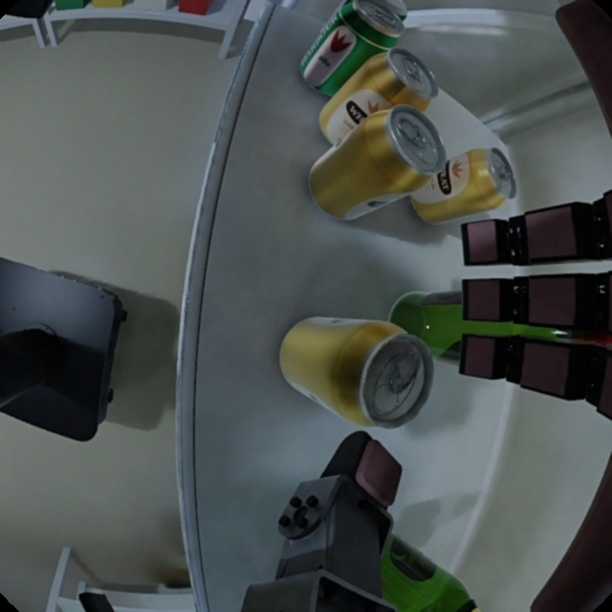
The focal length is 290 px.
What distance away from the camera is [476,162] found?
0.214 m

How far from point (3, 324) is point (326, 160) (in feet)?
3.628

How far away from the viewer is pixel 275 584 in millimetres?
47

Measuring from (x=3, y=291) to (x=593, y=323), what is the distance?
49.33 inches

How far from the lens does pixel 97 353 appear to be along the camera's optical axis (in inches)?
29.22

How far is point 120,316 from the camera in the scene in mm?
899

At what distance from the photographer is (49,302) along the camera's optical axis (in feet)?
2.195

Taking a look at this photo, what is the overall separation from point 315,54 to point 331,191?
158 mm

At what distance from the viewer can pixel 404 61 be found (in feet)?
0.535

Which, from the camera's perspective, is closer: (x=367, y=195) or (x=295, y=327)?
(x=367, y=195)

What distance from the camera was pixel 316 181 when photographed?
9.03 inches

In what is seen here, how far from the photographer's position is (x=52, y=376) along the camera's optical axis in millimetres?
657

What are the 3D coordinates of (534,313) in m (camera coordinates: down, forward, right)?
(0.004, 0.121, 0.122)

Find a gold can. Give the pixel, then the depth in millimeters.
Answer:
(458, 185), 237 millimeters

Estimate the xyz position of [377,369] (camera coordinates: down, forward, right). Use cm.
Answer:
(3.3, 14.6, 3.7)

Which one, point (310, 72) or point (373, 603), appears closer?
point (373, 603)

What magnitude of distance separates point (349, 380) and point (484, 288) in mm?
96

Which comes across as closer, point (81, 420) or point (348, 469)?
point (348, 469)
